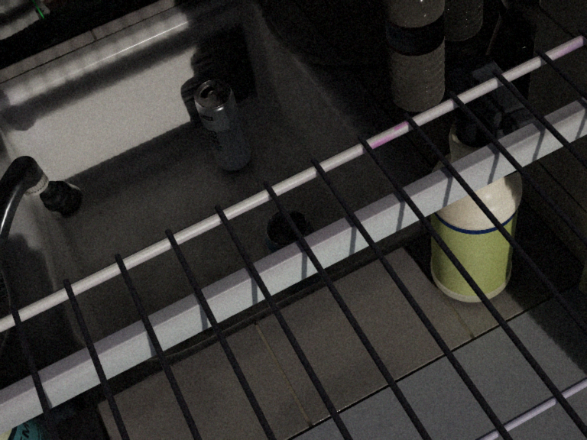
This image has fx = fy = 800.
What depth does the camera see point <371, 211> at?
A: 518 mm B: 364 mm
=> B
What depth does the camera see the silver can at <209, 108> at?
A: 590 mm B: 2130 mm C: 1121 mm
=> C
What depth does the camera see point <55, 80> at?
A: 248 mm B: 1094 mm C: 118 mm D: 521 mm
=> B
What depth does the camera see point <94, 178> at?
A: 1239 mm B: 609 mm
=> A
What depth does the camera see point <508, 109> at?
A: 302 mm B: 490 mm C: 186 mm
=> B
What depth does the camera see point <537, 235> at?
A: 724 mm B: 1580 mm C: 7517 mm D: 3446 mm
=> A
Would you say point <109, 4> lies more than 600 mm from where the camera is?
A: Yes B: No
=> A
